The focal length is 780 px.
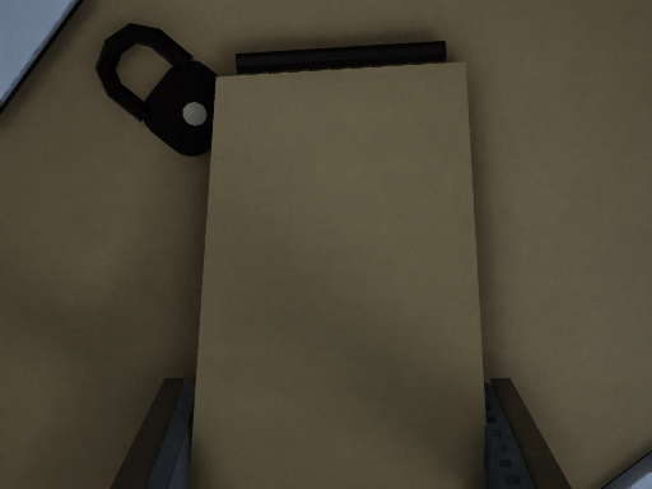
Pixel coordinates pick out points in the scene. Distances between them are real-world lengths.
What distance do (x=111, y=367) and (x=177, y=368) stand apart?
1.2 centimetres

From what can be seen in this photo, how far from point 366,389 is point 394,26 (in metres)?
0.056

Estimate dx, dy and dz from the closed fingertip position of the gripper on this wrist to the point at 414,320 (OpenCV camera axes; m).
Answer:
(0.012, -0.018, -0.018)

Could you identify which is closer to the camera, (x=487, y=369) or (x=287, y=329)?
(x=287, y=329)

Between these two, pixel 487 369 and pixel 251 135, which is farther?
pixel 487 369

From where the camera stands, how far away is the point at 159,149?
12.4cm

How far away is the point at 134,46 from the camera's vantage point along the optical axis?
0.117 m

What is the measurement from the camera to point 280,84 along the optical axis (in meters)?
0.116

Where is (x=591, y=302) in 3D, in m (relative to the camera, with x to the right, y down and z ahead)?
(0.046, 0.010, 0.136)

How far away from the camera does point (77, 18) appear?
115 millimetres

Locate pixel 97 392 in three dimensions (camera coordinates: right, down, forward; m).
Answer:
(-0.042, 0.027, 0.144)

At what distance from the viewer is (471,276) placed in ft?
0.393

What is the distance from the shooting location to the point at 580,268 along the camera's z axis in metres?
0.134

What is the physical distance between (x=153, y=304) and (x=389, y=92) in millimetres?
55

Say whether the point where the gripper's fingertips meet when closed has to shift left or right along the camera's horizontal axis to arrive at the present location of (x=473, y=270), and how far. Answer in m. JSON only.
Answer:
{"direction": "right", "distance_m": 0.021}

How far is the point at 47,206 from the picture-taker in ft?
0.420

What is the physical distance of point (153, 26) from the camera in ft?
0.381

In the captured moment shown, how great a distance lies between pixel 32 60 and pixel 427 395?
7.9 centimetres

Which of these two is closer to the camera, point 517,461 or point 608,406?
point 517,461

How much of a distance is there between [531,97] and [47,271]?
0.279ft

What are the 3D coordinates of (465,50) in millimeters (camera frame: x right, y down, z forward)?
(21, -29, 118)

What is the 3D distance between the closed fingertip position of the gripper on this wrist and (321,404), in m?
0.017

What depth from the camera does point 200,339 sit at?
12.1cm
